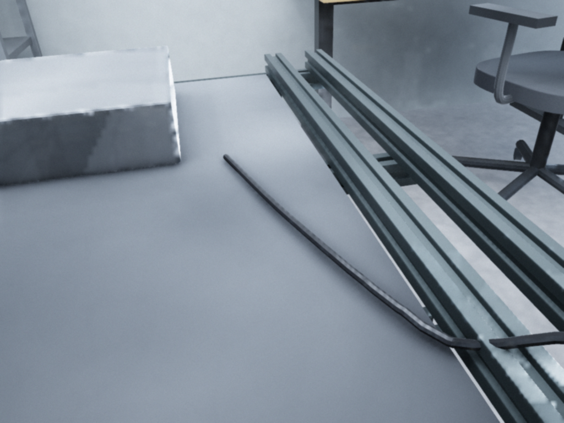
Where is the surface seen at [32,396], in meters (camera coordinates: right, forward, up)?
(-0.144, 0.271, -0.106)

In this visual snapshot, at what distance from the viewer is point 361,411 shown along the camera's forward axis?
0.837 ft

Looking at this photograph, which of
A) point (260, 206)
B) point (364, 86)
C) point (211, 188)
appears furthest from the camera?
point (364, 86)

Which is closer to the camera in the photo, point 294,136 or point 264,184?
point 264,184

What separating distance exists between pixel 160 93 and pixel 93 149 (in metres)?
0.092

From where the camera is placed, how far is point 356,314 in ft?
1.036

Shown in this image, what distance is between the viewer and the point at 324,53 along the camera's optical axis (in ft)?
2.623

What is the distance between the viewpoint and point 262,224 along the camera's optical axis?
411 mm

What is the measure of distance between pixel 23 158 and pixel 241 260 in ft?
0.887

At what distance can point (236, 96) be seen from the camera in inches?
27.63

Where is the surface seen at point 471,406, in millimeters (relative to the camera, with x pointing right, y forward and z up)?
(103, 255, -105)

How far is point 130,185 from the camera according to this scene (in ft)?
1.577

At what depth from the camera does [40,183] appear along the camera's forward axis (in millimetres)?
491

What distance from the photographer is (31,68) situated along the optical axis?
24.11 inches

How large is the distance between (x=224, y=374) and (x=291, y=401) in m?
0.043

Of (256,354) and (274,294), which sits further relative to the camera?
(274,294)

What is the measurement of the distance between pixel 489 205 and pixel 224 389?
25.9cm
